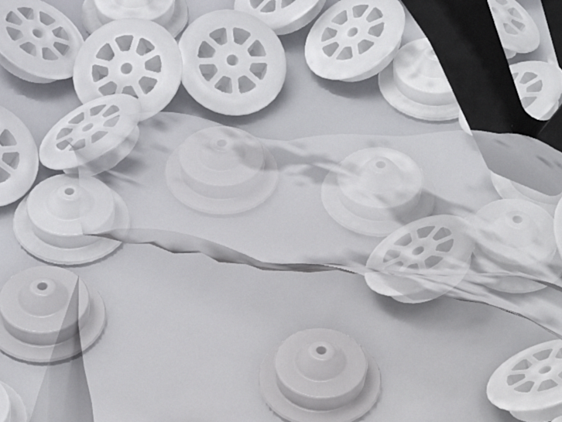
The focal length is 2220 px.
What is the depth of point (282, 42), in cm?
58.4
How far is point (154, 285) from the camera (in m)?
0.528
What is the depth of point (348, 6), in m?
0.576
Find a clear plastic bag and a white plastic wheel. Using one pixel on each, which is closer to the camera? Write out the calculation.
Clear plastic bag: pixel (517, 203), depth ≈ 28.3 cm
White plastic wheel: pixel (297, 379), depth ≈ 50.2 cm
Comparison: 28.3 < 50.2
Answer: clear plastic bag
